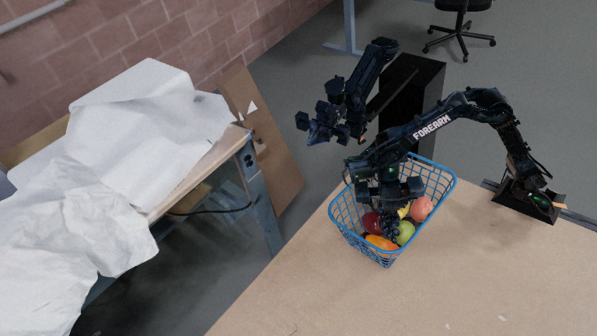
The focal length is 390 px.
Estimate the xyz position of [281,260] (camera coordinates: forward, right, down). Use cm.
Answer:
(119.1, -5.1, 28.1)

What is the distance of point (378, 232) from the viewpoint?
1.150 metres

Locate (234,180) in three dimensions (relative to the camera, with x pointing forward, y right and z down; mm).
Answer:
(2803, -461, 87)

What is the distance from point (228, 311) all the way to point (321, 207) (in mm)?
441

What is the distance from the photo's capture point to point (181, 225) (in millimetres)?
2579

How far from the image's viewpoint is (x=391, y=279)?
1.099 metres

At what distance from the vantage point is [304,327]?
3.404 feet

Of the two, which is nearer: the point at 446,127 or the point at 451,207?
the point at 451,207

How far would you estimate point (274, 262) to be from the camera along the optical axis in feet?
3.901

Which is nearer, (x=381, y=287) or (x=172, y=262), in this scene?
(x=381, y=287)

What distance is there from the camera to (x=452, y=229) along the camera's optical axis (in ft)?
3.888

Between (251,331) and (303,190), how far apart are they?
163.0 centimetres

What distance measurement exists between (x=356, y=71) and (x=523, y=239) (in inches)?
28.49

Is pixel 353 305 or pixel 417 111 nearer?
pixel 353 305

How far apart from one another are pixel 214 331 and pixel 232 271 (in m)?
1.239

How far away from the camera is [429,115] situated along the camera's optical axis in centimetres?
89.6

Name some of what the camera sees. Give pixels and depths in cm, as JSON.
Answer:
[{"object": "black grapes", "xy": [388, 219], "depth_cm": 110.3}, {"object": "blue plastic basket", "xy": [434, 210], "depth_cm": 103.0}]

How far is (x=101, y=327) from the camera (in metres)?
2.147
